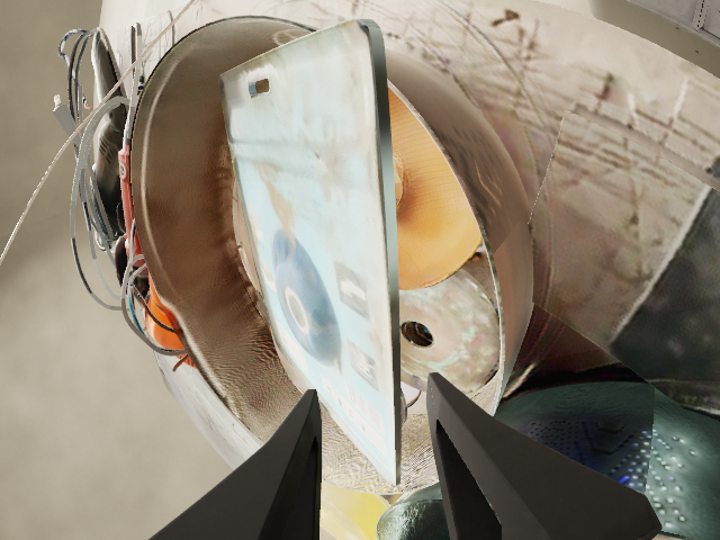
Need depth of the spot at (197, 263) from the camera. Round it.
0.31 metres
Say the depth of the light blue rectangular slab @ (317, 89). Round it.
0.10 metres
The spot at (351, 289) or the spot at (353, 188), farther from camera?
the spot at (351, 289)
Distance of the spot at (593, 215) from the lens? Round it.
0.13 metres
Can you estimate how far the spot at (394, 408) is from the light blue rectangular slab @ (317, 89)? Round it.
0.11 metres
